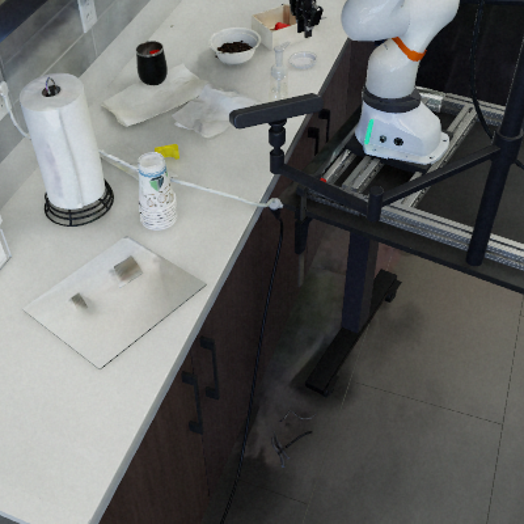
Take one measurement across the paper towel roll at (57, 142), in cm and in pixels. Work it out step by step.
Real size ~ 13.6 cm
Endpoints: (34, 148), (94, 134)
Size in pixels = sqrt((94 - 34)**2 + (148 - 134)**2) = 62 px
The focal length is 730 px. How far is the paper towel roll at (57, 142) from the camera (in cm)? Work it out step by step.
Depth = focal length * real size / size in pixels = 730 * 13.6 / 62 = 160.1 cm
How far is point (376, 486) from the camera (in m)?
2.10
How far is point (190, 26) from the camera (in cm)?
237.1
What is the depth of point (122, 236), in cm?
169.5
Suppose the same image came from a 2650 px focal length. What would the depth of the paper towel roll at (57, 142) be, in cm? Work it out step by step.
Depth = focal length * real size / size in pixels = 2650 * 13.6 / 62 = 581.3 cm
